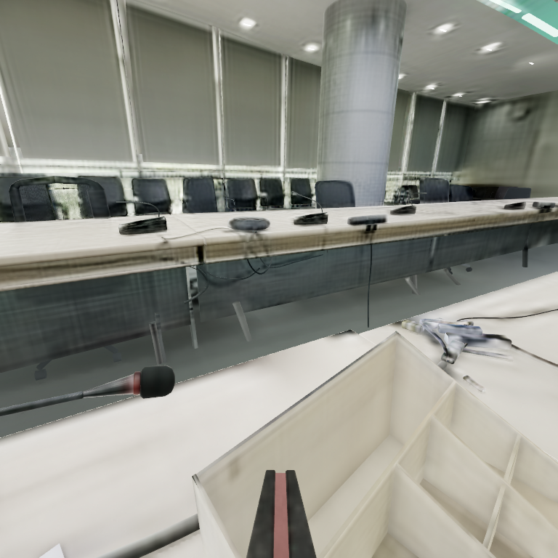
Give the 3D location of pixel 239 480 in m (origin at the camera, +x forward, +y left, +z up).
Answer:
(0.175, 0.023, -0.118)

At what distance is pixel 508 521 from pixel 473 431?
0.069m

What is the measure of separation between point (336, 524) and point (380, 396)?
112 millimetres

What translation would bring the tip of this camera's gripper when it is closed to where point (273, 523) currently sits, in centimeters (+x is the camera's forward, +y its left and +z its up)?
(-2.9, 0.2, 1.3)

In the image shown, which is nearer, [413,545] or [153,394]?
[413,545]

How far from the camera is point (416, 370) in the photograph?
287mm

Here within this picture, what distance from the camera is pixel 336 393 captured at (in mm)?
234

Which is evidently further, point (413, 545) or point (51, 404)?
point (51, 404)

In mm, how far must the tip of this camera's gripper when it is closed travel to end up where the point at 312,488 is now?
134

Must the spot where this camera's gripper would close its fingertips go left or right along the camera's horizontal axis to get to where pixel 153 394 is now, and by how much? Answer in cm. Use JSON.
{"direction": "left", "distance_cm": 11.6}

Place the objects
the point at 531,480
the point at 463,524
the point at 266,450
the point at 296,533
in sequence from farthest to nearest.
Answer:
the point at 531,480 → the point at 463,524 → the point at 266,450 → the point at 296,533

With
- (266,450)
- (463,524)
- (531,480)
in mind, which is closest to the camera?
(266,450)

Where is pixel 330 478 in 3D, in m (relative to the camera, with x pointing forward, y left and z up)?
(0.254, -0.044, -0.170)

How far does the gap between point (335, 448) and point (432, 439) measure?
76 millimetres

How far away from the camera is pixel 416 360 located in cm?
28.5

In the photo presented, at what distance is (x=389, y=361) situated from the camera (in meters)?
0.294

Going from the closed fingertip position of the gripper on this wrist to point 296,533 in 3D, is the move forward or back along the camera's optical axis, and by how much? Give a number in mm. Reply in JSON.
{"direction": "back", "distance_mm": 34}

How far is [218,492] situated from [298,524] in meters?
0.087

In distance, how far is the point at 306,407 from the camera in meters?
0.208

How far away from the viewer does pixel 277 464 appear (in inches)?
7.82

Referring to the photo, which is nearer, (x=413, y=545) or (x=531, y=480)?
(x=413, y=545)

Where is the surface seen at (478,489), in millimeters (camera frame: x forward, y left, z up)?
(210, -141, -148)

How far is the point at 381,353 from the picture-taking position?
27.8cm

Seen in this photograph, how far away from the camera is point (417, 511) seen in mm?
184

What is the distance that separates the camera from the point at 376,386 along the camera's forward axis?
0.931 ft

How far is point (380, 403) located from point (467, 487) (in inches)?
3.63

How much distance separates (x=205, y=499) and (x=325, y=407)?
109 millimetres
